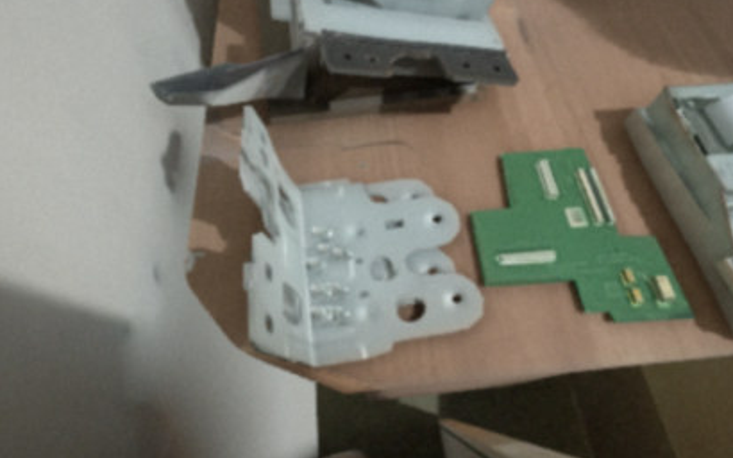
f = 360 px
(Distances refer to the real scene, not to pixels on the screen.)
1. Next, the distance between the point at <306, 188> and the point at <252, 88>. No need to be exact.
About 7 cm apart.
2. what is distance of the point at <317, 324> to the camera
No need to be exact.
Roughly 18 cm from the viewpoint.
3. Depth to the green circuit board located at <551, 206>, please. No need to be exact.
Roughly 21 cm.
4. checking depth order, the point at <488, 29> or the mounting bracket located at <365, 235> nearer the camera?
That's the mounting bracket located at <365, 235>.
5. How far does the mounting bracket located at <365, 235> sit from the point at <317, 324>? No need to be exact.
Looks like 6 cm.
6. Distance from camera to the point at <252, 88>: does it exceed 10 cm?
yes
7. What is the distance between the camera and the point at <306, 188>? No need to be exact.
Its depth is about 22 cm.
